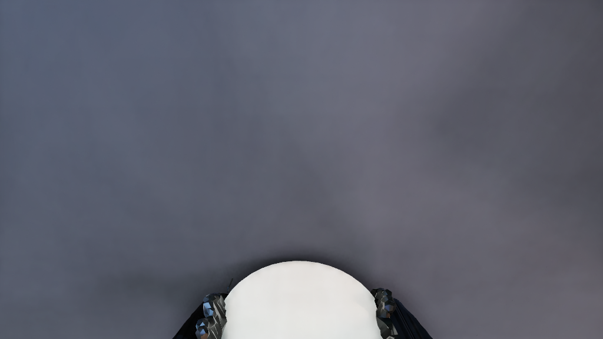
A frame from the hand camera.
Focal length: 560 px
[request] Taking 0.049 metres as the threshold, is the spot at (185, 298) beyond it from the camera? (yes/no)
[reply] Yes
